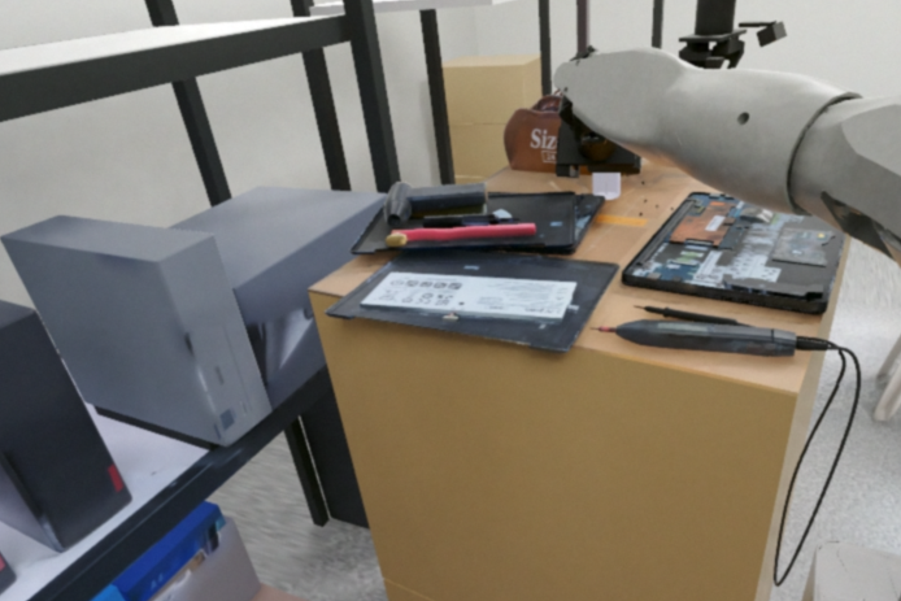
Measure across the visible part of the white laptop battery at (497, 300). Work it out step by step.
Physical size: about 23.4 cm
Edges: (368, 294), (575, 305)
Size in pixels = sqrt((575 - 368)^2 + (305 - 294)^2) = 207 px
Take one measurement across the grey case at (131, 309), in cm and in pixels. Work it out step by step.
Physical size: about 30.3 cm
Edges: (101, 219), (174, 438)
Size in pixels = sqrt((174 - 101)^2 + (438 - 219)^2) = 231 px
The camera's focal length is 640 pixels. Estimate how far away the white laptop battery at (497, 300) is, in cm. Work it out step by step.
Distance from the camera = focal length * physical size / size in pixels = 640 * 23.4 / 207 = 72.3 cm
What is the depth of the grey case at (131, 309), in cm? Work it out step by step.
Distance from the camera = focal length * physical size / size in pixels = 640 * 30.3 / 231 = 83.9 cm
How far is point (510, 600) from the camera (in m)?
0.878
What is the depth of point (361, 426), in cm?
85.5
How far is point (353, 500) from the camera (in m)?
1.801
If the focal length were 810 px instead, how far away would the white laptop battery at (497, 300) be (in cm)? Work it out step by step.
Distance from the camera = focal length * physical size / size in pixels = 810 * 23.4 / 207 = 91.6 cm
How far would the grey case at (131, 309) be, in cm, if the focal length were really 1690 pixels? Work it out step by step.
Distance from the camera = focal length * physical size / size in pixels = 1690 * 30.3 / 231 = 221.7 cm
